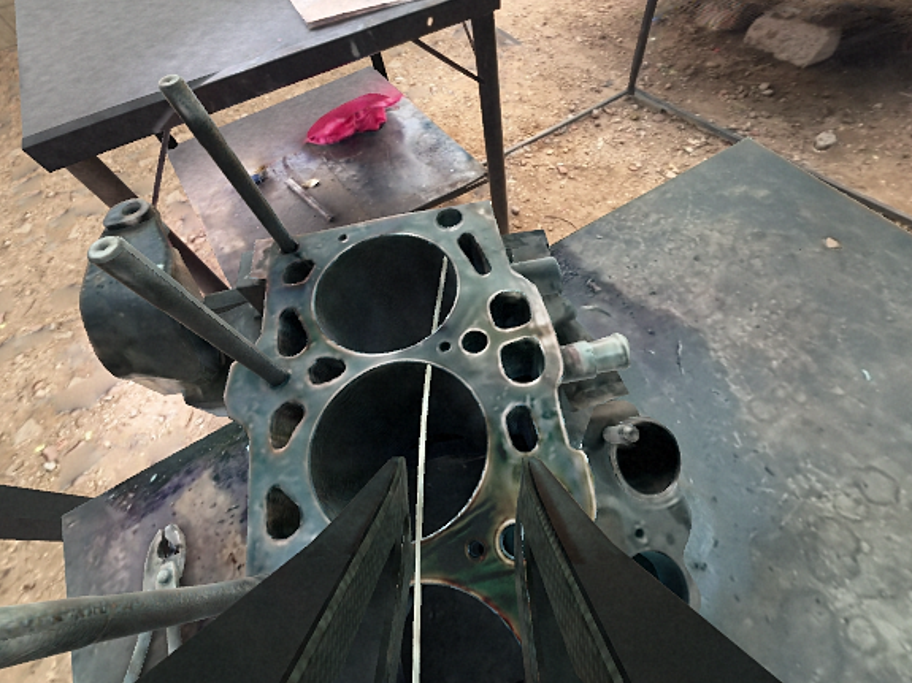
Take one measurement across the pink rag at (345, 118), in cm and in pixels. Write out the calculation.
Actual size ≈ 36.3 cm
Edges: (309, 129), (399, 104)
Size in pixels = √((399 − 309)² + (129 − 104)²) = 93 px
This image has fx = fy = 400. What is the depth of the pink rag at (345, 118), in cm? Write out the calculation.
Depth = focal length × actual size / size in pixels = 400 × 36.3 / 93 = 156.1 cm
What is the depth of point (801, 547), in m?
0.344
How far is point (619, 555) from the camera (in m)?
0.056
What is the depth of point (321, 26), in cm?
84.8
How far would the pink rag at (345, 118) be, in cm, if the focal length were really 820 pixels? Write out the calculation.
Depth = focal length × actual size / size in pixels = 820 × 36.3 / 93 = 320.1 cm
